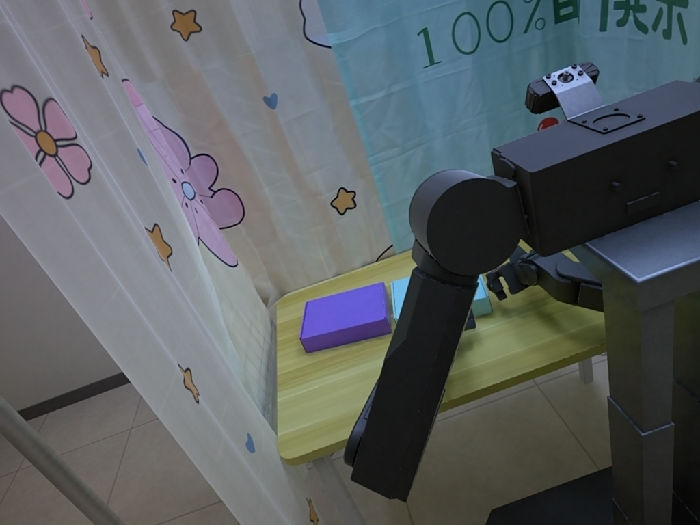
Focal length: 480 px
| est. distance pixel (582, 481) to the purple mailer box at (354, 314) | 72.6 centimetres |
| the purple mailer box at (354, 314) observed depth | 119.5 centimetres |
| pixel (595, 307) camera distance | 89.8 centimetres |
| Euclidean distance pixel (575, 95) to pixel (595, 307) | 43.9 centimetres |
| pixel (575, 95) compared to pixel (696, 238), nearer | pixel (696, 238) |
